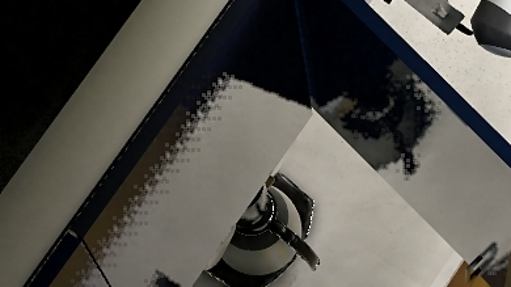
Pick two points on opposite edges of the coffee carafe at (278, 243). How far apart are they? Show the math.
True span ≈ 12.5 cm
Edge pixels: (253, 275), (299, 219)
Span in the image = √((299 - 253)² + (275 - 219)²) = 72 px
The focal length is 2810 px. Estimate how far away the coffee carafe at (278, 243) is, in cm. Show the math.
Depth = focal length × true span / span in the image = 2810 × 12.5 / 72 = 487.8 cm
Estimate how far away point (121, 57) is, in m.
3.17
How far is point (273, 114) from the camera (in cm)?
400.9
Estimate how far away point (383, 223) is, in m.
4.82
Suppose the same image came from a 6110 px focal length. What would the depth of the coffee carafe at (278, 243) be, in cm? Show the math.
Depth = focal length × true span / span in the image = 6110 × 12.5 / 72 = 1060.8 cm
